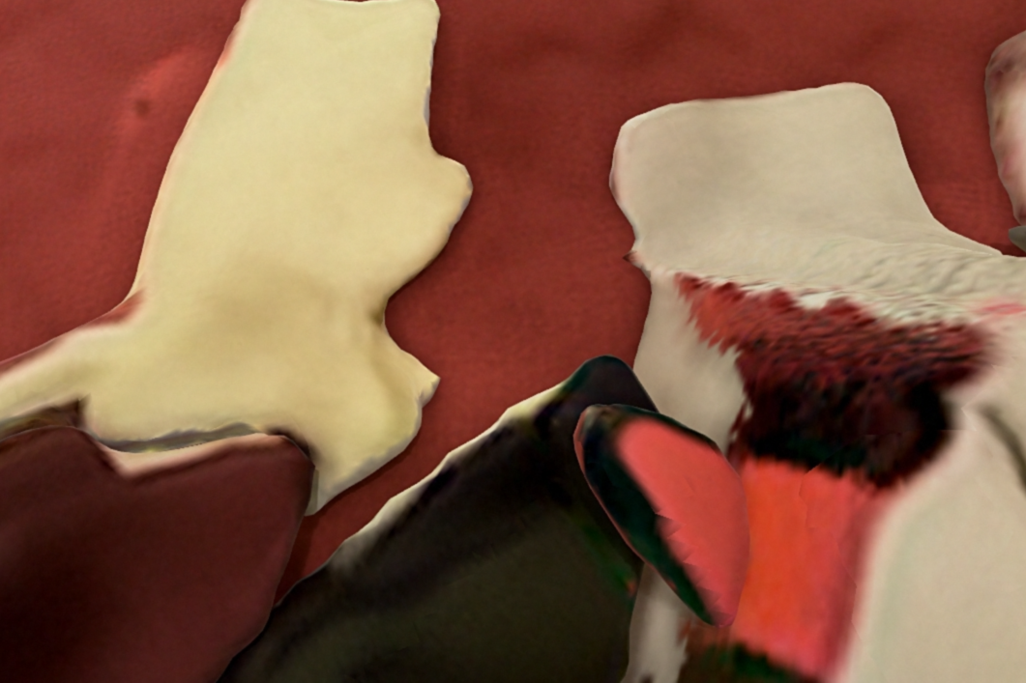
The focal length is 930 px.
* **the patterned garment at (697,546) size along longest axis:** 69 millimetres
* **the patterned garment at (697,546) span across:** 40 millimetres
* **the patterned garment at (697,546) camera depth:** 269 millimetres
